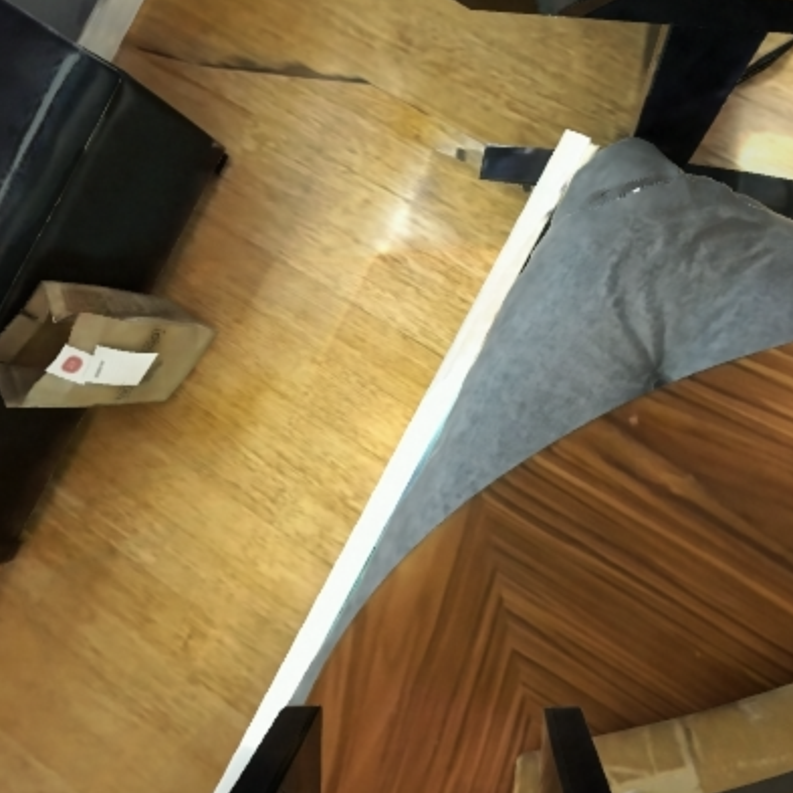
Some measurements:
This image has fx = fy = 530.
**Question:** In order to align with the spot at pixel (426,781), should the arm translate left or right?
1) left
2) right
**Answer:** 1

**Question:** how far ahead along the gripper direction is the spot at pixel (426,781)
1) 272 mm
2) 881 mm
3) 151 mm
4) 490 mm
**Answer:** 3

